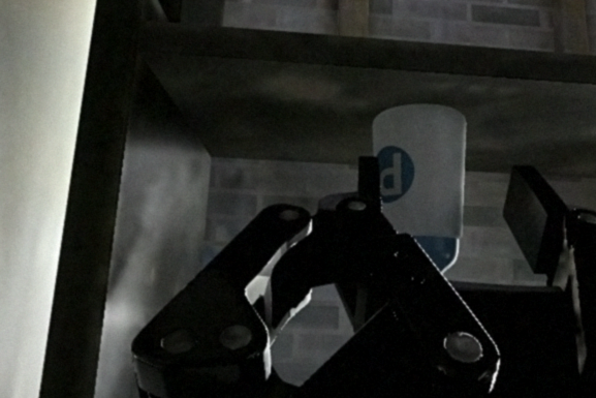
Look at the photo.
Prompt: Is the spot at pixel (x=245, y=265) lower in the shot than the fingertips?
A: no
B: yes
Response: B

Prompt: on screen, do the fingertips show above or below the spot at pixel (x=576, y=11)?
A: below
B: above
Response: A

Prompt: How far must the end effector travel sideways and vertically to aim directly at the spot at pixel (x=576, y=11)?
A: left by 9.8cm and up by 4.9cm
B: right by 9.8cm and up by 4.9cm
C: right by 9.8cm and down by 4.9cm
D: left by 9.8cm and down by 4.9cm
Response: B

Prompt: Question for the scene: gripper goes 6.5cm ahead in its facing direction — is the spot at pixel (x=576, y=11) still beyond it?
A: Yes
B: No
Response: A

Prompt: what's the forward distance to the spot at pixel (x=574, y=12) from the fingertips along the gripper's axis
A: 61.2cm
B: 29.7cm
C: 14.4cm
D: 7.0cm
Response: C

